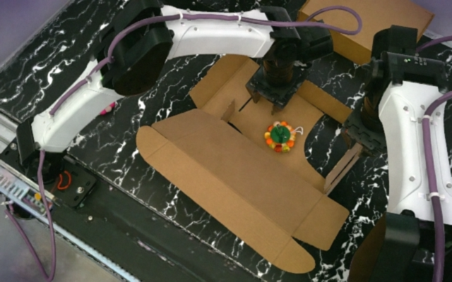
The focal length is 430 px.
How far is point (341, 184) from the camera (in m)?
0.89
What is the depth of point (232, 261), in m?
0.82
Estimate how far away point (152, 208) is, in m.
0.87
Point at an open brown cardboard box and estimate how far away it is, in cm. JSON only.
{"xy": [181, 149], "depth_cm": 72.3}
